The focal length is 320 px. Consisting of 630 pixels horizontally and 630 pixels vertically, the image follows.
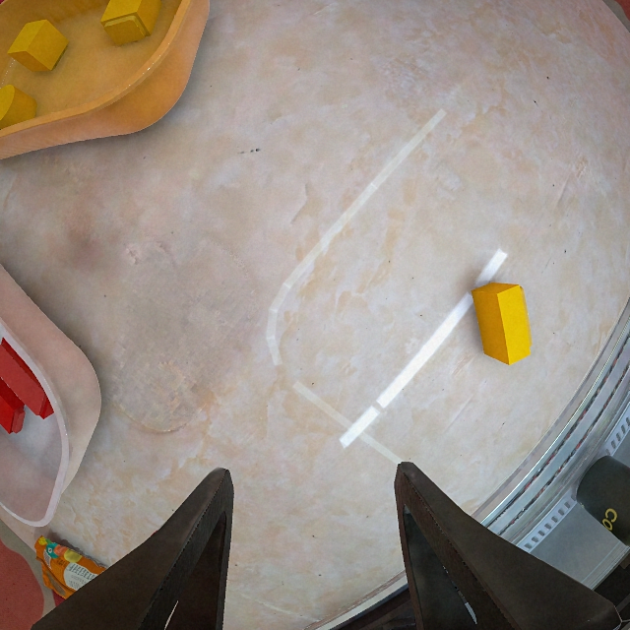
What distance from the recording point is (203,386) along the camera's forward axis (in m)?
0.200

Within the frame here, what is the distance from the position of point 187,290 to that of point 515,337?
0.208 meters

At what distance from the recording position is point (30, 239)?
0.177m

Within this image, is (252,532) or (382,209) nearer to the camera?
(382,209)

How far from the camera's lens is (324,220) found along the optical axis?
0.626 feet

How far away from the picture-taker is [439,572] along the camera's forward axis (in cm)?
6.8

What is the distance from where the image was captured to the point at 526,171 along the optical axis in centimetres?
19.4

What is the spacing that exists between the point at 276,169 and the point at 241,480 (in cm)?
21.5

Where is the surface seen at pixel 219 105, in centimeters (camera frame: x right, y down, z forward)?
(-6.4, -13.9, 17.6)

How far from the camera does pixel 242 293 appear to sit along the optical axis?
194mm

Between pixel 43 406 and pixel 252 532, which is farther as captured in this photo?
pixel 252 532

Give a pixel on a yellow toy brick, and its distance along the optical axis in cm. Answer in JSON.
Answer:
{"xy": [511, 323], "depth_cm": 17.4}

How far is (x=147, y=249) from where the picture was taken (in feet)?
0.609

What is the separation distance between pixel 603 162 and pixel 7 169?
21.39 inches

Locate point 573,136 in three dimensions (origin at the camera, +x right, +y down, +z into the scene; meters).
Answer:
(0.232, -0.160, 0.191)

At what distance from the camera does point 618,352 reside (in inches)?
8.97

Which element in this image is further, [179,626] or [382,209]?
[382,209]

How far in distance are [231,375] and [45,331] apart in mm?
133
